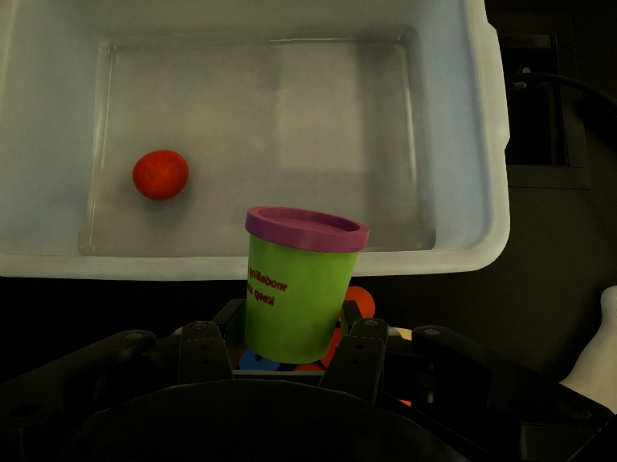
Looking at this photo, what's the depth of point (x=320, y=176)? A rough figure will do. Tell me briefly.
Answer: I'd say 0.36 m.
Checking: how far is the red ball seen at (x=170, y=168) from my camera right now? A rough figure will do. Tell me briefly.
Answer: Somewhere near 0.32 m.
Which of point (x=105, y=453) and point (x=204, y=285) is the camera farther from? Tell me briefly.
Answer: Point (x=204, y=285) is the more distant one.
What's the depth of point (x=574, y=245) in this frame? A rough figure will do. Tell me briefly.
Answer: 0.35 m, roughly.
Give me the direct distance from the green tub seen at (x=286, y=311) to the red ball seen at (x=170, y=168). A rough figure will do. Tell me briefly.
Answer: The distance is about 0.22 m.
